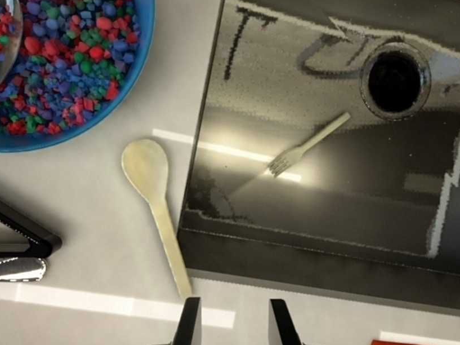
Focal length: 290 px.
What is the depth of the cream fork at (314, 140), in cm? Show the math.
Real size ≈ 14.6 cm
Edge pixels: (270, 170), (350, 116)
Apparent size = √((350 − 270)² + (170 − 116)²) = 97 px
Distance from the camera = focal length × real size ÷ apparent size = 290 × 14.6 ÷ 97 = 43.6 cm
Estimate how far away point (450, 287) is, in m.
0.391
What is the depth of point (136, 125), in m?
0.239
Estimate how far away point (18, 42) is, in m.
0.177
